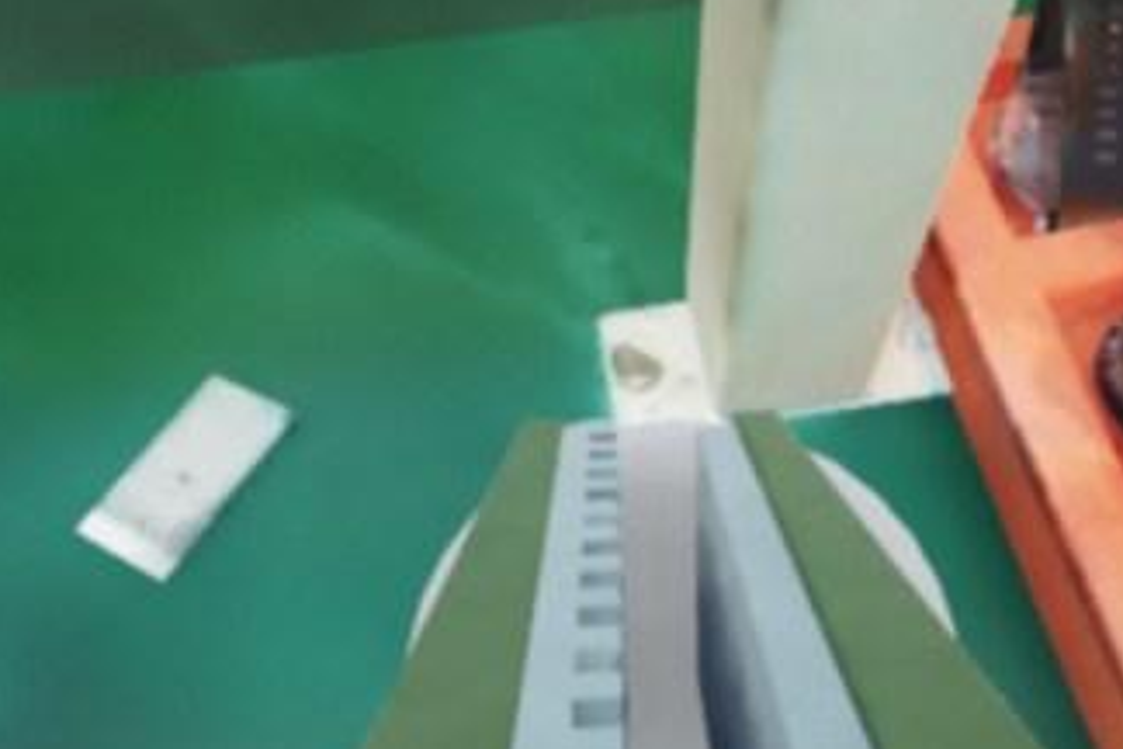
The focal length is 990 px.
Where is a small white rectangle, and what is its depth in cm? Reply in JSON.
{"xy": [209, 459], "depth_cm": 24.8}
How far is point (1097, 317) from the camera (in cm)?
25.7
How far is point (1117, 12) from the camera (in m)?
0.249
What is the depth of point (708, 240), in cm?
22.3
